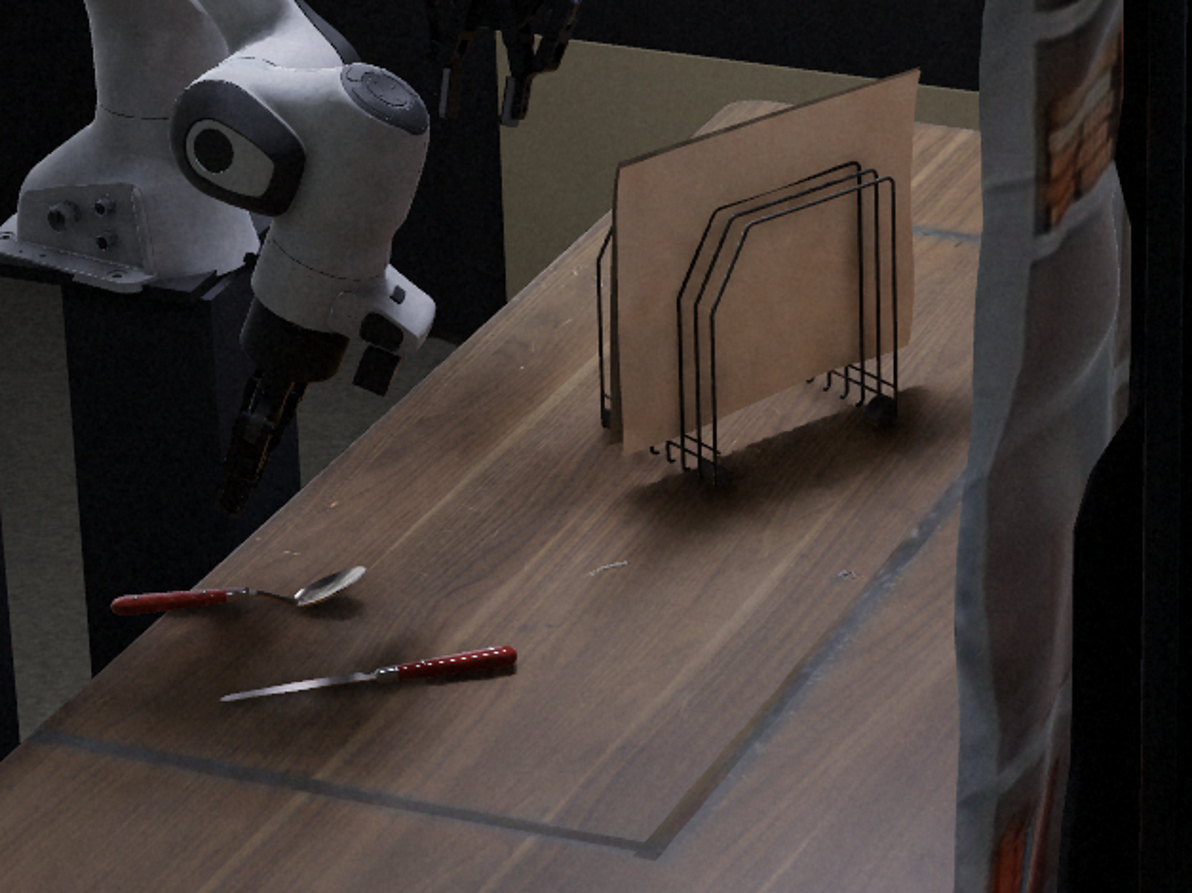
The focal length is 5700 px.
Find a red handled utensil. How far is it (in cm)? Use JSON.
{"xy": [208, 595], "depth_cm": 416.4}
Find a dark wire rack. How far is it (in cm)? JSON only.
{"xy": [883, 405], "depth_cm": 439.6}
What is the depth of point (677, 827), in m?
3.848
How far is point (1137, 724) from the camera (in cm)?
371.4
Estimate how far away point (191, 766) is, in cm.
395.4
